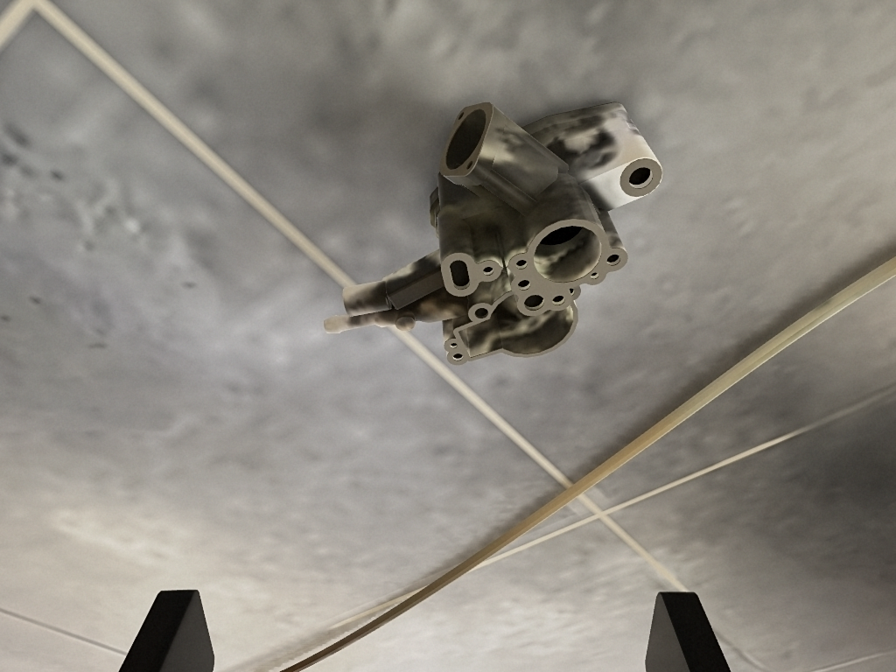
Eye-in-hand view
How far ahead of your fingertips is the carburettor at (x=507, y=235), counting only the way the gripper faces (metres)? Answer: 0.123
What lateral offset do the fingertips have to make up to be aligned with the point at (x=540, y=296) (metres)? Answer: 0.037 to the right
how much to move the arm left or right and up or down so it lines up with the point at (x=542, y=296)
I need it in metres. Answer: 0.038 to the right and 0.014 up
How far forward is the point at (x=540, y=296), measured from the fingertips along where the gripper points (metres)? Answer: 0.118
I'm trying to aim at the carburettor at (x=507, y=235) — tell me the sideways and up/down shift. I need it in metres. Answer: 0.025 to the right and 0.034 up
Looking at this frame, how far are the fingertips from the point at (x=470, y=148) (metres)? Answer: 0.165
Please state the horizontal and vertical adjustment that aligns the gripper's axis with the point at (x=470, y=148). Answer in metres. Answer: 0.012 to the right and 0.059 up
